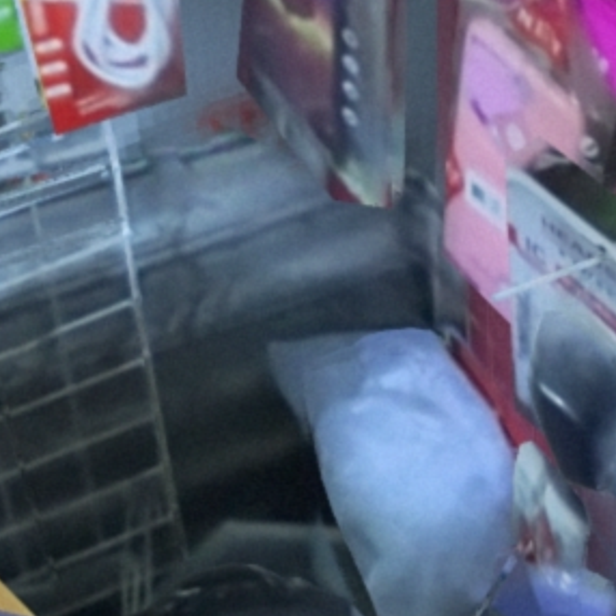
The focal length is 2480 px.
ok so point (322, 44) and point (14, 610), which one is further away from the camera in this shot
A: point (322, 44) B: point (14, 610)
A
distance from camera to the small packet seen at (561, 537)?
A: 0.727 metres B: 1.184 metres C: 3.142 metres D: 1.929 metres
B
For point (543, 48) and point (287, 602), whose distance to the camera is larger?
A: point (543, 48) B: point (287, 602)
B
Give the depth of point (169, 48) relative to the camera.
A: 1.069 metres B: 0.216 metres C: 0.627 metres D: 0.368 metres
A
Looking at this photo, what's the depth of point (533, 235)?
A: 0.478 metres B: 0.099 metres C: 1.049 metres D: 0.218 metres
C
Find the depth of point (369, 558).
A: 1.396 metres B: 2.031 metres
A
